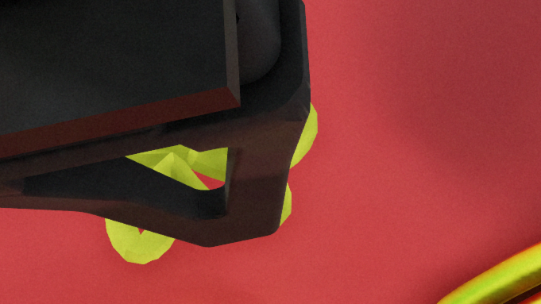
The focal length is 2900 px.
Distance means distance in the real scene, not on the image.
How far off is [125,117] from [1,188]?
0.163 ft

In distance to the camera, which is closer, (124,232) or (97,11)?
(97,11)

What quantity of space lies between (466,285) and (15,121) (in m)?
0.141

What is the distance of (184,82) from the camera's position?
404mm

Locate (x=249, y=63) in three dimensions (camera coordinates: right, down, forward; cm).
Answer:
(-0.3, -1.3, 43.1)

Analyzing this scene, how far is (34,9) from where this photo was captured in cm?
41.9

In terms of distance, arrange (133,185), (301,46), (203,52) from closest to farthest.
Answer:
(203,52) → (301,46) → (133,185)

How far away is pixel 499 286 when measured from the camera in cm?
52.7

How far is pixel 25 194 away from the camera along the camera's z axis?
0.461 m

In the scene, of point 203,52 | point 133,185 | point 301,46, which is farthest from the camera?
point 133,185

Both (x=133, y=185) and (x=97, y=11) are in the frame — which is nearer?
(x=97, y=11)

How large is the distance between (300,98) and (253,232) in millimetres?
75

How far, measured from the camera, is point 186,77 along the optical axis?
1.327 feet

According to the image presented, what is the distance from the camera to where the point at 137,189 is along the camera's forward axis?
1.590ft

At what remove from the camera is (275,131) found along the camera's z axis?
1.448 feet

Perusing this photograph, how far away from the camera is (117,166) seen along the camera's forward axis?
48.2 centimetres

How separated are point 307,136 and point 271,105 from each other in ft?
0.274

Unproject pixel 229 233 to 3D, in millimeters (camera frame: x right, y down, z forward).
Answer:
(-7, 14, 504)

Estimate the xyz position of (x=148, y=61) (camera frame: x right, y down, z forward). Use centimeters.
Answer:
(-1.7, -1.3, 40.8)

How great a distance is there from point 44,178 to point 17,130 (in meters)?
0.057

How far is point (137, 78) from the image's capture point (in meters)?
0.407
